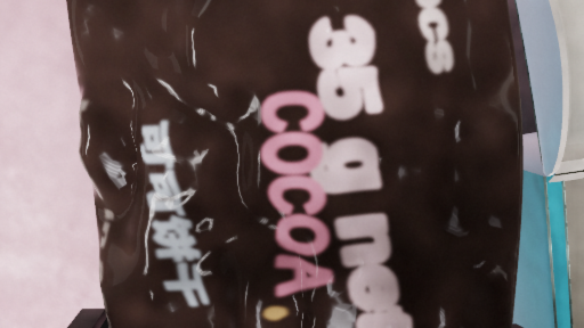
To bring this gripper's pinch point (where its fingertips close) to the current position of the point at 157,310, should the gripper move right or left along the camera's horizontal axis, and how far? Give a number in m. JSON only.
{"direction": "left", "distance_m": 0.025}

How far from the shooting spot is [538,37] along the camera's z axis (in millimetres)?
182

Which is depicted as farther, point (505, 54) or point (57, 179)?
point (57, 179)

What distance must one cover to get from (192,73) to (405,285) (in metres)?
0.06

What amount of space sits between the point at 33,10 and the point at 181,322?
0.21 m

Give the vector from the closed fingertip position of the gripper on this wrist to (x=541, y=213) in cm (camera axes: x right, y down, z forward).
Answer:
(7.9, -2.5, 5.8)

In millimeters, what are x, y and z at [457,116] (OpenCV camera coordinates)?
(29, -8, 118)

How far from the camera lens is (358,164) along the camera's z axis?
0.12 m

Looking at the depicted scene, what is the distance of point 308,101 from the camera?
4.72 inches

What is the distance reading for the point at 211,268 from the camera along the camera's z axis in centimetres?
12.6

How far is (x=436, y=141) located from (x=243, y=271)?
0.04 meters

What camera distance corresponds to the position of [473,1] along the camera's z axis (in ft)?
0.39

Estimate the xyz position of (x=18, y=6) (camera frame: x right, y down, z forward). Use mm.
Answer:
(-118, -68, 286)

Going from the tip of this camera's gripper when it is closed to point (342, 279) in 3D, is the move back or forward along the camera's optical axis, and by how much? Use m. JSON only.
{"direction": "back", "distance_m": 0.026}

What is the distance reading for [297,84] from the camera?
0.12m

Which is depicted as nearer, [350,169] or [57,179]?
[350,169]

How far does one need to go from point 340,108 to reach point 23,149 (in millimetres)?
218

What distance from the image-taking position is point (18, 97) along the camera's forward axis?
292 millimetres

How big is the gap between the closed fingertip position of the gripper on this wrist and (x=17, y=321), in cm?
20.7

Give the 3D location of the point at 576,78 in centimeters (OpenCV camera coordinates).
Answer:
(8.6, -2.6, 20.0)

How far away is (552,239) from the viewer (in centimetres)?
20.4

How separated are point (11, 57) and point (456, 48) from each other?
231mm

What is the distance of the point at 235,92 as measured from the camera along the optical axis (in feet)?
0.39

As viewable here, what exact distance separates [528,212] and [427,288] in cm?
10.6

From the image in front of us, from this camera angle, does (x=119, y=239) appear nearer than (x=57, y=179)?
Yes
